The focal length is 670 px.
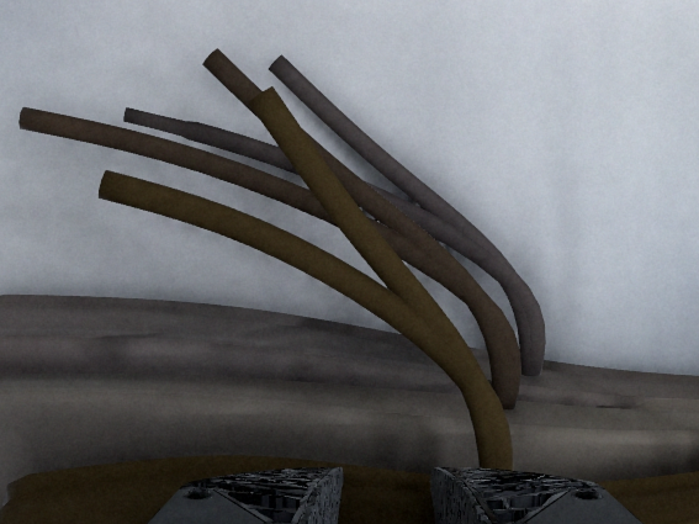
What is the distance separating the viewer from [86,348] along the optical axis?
0.663ft

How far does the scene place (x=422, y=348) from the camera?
0.160 m

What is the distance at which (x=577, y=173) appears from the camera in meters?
0.234

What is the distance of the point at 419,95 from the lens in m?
0.232

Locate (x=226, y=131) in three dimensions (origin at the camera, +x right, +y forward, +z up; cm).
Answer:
(-4.3, 23.7, 4.6)

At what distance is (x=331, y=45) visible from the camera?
230 millimetres

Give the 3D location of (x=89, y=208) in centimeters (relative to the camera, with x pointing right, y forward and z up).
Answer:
(-9.4, 24.7, 1.9)

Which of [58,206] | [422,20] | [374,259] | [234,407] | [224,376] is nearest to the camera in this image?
[374,259]

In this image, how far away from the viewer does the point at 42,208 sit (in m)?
0.248

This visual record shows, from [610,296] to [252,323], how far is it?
130 mm

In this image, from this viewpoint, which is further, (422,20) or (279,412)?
(422,20)

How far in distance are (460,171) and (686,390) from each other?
0.111m

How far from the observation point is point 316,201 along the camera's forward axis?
20.5 cm

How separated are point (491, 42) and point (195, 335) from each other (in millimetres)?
139

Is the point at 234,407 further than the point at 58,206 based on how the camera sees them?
No

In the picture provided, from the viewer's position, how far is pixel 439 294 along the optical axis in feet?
0.806

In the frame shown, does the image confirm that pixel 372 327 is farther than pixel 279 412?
Yes

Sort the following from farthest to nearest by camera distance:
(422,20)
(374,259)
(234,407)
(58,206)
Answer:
(58,206) → (422,20) → (234,407) → (374,259)

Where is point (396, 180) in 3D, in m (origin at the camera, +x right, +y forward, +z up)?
(0.016, 0.230, 0.028)

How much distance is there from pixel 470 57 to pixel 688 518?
0.155 metres

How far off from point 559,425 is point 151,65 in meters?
0.180

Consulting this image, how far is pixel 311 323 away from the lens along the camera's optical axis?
24.4 centimetres

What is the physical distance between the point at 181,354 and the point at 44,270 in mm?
84
